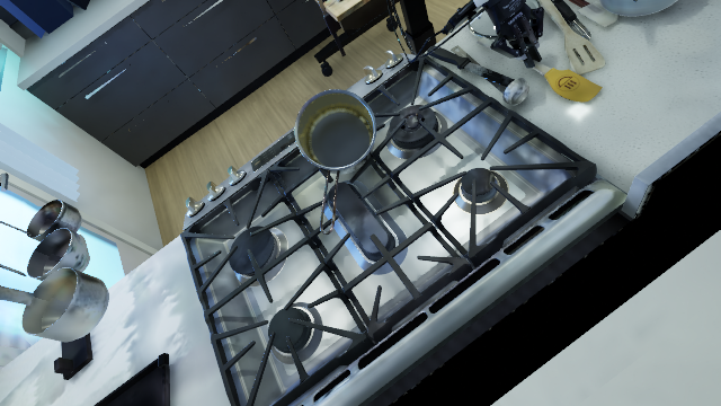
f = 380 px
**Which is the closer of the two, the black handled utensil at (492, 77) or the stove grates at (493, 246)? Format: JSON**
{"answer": "stove grates"}

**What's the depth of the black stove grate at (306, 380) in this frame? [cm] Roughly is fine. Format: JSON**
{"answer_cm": 65}

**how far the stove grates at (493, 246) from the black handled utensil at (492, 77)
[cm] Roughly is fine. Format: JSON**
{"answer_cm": 44}

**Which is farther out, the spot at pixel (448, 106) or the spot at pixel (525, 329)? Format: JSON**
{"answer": "spot at pixel (448, 106)"}

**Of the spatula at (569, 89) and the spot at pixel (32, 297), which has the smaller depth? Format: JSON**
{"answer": "spot at pixel (32, 297)"}

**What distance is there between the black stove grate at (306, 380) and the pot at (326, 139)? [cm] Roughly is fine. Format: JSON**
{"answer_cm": 51}

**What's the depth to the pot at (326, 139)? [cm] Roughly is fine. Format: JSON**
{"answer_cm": 89}

